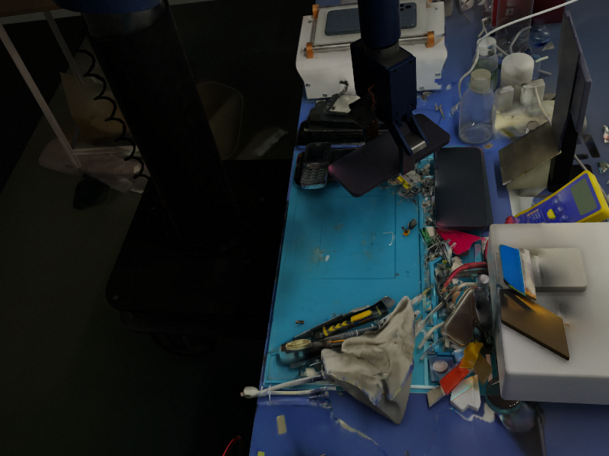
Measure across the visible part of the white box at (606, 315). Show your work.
True span ≈ 22.0 cm
Endpoints: (605, 222), (608, 404)
Apparent span = √((608 - 605)² + (404 - 222)²) = 182 px
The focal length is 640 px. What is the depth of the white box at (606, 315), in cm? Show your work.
Distance = focal length · true span / apparent span = 640 · 22.0 / 182 = 77.4 cm
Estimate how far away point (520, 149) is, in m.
0.974
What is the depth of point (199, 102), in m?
1.277
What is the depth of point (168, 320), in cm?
153.8
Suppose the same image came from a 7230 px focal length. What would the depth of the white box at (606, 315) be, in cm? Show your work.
Distance = focal length · true span / apparent span = 7230 · 22.0 / 182 = 874.0 cm
